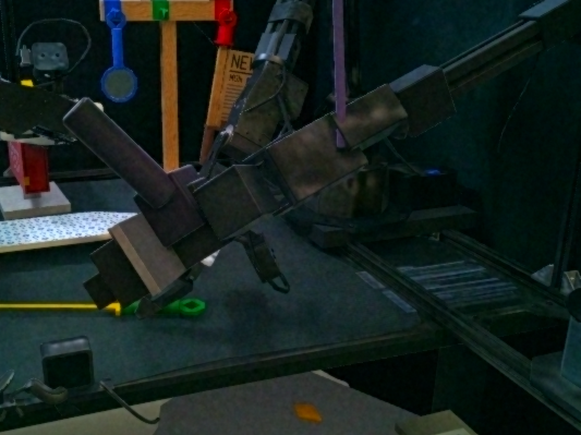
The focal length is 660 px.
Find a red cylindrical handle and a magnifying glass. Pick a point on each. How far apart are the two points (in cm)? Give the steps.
Red cylindrical handle: pixel (225, 34), depth ≈ 118.4 cm
Magnifying glass: pixel (120, 91), depth ≈ 117.1 cm
Offset in the image plane ≈ 21.1 cm
Depth offset = 118.4 − 117.1 = 1.3 cm
Straight-line distance = √(offset in the image plane² + depth offset²) = √(21.1² + 1.3²) = 21.1 cm
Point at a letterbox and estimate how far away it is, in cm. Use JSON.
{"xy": [25, 166], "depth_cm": 108.1}
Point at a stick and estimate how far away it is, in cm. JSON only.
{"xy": [207, 144], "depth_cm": 124.4}
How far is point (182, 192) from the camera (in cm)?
45.0
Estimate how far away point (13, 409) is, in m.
0.617
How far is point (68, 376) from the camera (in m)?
0.626
